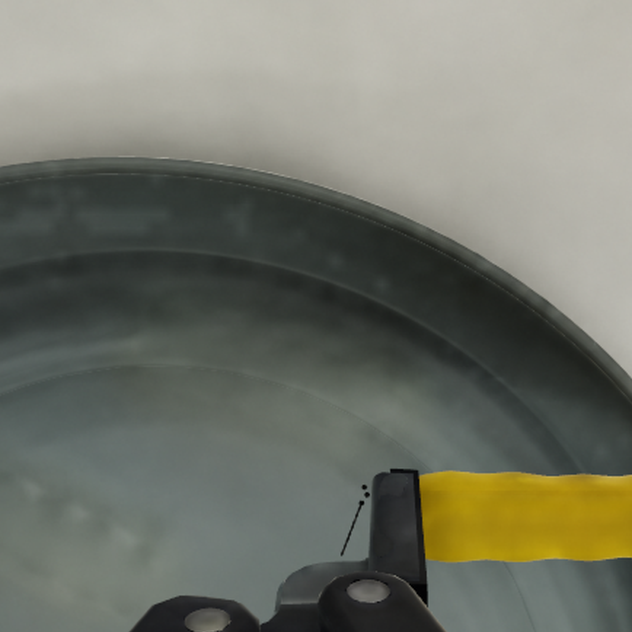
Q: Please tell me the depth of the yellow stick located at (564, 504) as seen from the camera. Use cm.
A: 16.1 cm
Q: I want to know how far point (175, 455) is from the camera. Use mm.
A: 223 mm
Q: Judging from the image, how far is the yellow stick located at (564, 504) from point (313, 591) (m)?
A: 0.048 m
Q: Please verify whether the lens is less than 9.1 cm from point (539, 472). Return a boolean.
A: false
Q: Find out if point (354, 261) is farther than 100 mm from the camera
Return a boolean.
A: true
